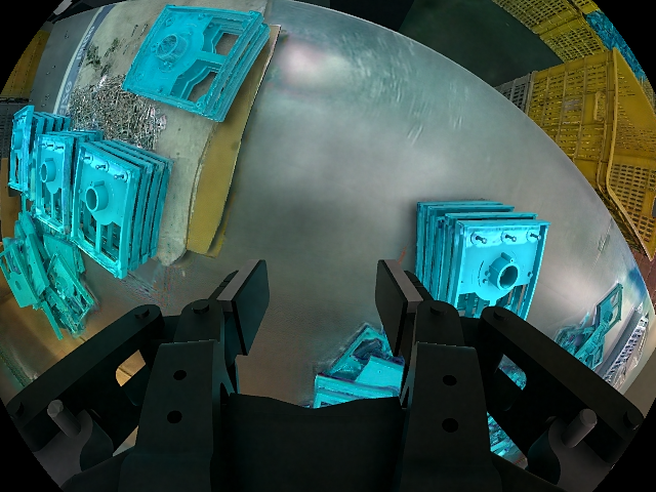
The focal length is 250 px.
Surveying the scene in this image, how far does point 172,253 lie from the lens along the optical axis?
245 millimetres

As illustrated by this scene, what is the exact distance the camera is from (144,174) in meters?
0.173

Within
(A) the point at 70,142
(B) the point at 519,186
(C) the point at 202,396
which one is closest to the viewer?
(C) the point at 202,396

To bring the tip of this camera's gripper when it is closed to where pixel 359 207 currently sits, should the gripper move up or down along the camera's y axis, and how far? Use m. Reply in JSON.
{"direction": "up", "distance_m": 0.056}

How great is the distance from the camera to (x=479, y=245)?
16.9 centimetres

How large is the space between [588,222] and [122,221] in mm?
616

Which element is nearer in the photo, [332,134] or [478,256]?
[478,256]

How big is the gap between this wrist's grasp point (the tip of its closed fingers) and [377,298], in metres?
0.025

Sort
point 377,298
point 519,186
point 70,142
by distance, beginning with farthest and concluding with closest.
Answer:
point 519,186
point 70,142
point 377,298

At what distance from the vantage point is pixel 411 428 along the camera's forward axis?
25 mm

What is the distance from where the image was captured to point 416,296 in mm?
71

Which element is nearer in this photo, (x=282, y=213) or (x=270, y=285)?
(x=282, y=213)

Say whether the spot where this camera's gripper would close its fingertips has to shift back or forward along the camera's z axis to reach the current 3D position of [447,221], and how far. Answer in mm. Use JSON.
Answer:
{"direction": "forward", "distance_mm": 75}

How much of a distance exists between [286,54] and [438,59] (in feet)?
0.529

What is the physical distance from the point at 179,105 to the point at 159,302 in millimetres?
269

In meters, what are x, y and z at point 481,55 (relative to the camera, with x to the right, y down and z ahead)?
(0.709, -0.879, 0.755)

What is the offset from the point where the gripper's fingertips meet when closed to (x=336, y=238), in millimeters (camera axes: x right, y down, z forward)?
(12, -24, 158)

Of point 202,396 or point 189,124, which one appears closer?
point 202,396

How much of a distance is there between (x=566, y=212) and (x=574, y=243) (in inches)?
2.51

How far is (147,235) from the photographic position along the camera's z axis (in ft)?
0.708

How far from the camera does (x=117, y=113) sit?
183mm

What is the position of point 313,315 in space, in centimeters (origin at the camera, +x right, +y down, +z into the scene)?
(-1.8, 8.3, 29.2)

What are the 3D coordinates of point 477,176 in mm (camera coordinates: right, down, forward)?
(167, -77, 236)

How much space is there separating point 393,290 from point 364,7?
1.629 feet

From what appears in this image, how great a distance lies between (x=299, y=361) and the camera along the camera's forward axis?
0.317 meters

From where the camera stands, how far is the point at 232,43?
176 millimetres

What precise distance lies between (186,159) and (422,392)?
261 millimetres
